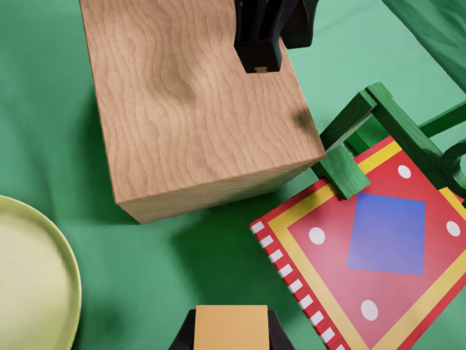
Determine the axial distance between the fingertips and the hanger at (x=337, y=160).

3.9 inches

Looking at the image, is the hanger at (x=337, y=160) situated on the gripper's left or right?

right

